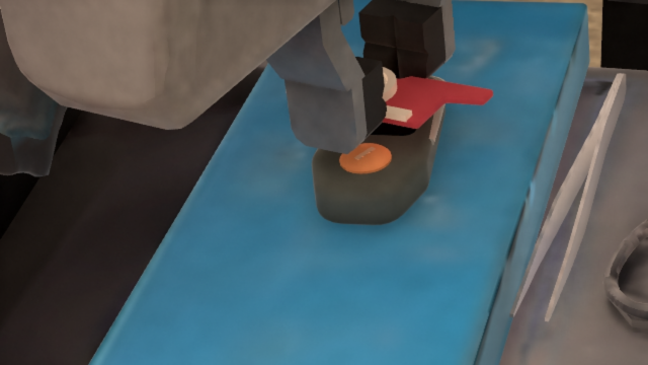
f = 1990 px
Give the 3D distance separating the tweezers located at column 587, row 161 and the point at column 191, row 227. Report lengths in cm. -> 10.4
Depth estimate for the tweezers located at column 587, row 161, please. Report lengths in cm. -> 49.9
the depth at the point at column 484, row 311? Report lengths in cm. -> 42.5
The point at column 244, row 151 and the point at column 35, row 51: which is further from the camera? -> point at column 244, row 151
